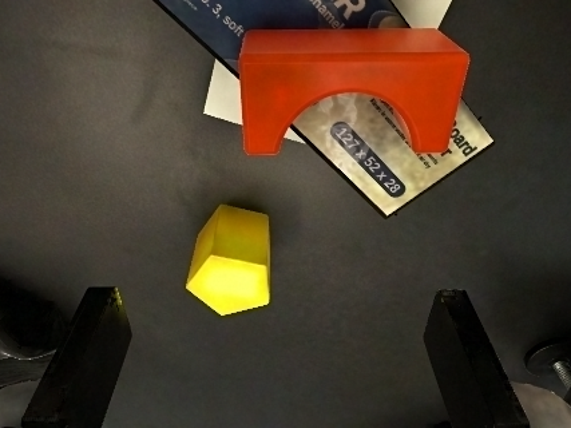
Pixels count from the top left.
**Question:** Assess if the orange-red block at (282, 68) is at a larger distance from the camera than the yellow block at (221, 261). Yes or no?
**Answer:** no

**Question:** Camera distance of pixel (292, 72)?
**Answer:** 11.2 cm

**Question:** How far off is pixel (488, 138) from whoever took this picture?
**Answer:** 15.6 cm

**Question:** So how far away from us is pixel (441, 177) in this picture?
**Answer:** 16.6 cm

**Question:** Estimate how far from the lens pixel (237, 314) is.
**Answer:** 27.3 cm

